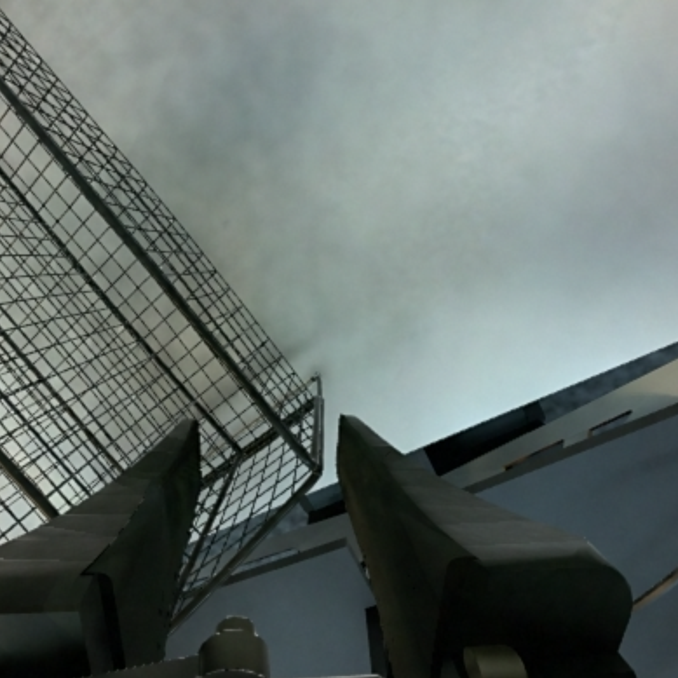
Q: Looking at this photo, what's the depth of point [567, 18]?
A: 21.7 cm
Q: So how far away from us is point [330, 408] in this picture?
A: 26.3 cm
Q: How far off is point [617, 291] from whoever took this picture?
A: 25.5 cm
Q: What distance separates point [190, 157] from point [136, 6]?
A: 9.9 cm
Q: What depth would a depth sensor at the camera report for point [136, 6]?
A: 19.3 cm
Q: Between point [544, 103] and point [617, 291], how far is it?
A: 12.2 cm
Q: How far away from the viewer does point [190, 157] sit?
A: 21.7 cm
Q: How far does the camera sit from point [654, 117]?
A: 23.3 cm
